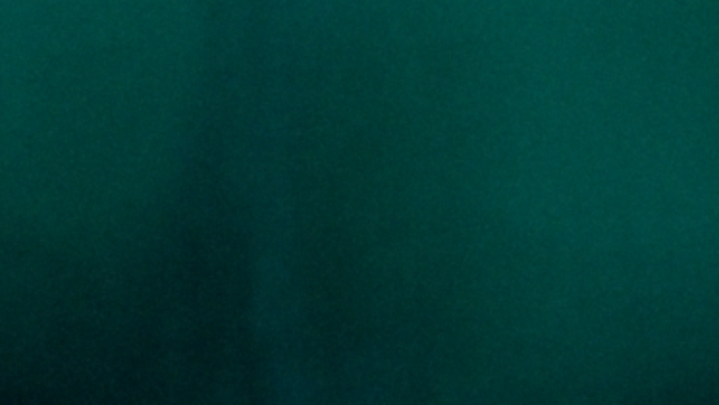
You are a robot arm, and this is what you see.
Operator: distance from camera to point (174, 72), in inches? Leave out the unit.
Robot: 1.9
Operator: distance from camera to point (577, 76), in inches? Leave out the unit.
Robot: 2.0
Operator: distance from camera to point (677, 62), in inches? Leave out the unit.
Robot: 2.1
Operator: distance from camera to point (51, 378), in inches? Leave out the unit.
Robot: 1.9
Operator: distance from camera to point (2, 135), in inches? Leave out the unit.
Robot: 2.1
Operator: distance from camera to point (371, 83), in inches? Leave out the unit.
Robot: 1.9
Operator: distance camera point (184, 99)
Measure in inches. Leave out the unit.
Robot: 1.9
